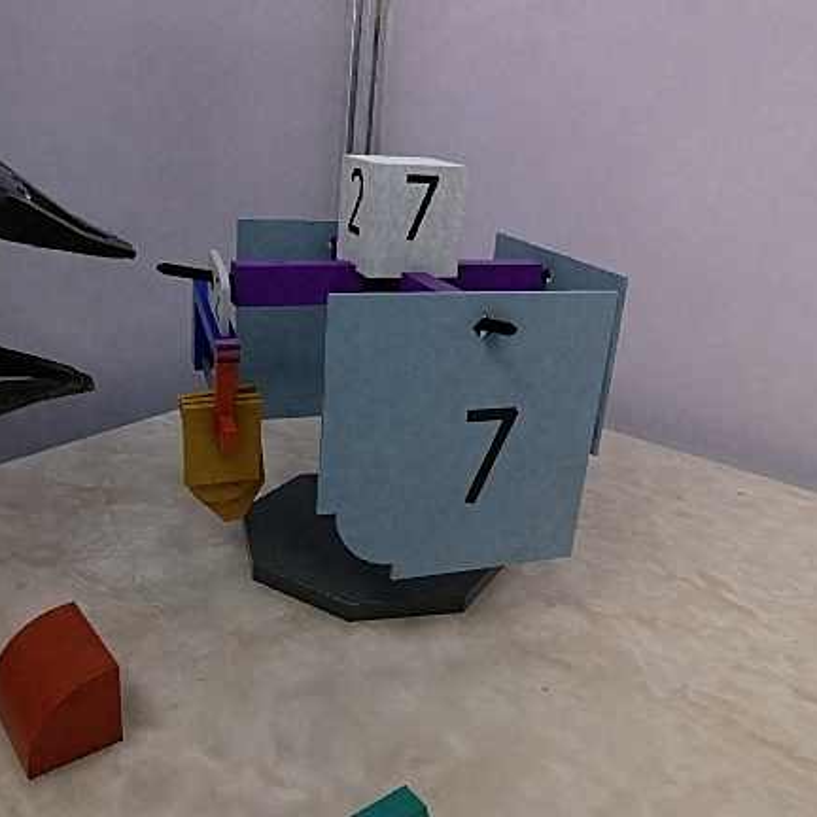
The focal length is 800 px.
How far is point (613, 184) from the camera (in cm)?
72.0
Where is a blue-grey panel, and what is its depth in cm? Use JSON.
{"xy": [417, 388], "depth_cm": 36.0}
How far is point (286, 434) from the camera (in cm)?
67.4
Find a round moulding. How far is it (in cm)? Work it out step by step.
Pixel: (67, 664)
Edges: (27, 624), (88, 756)
Size in the image = sqrt((88 - 27)**2 + (756 - 624)**2) = 145 px
True size ~ 6.4 cm
Depth = focal length * true size / size in the image = 800 * 6.4 / 145 = 35.3 cm
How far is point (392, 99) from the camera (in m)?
0.845
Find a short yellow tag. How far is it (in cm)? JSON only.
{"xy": [203, 456], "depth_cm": 43.8}
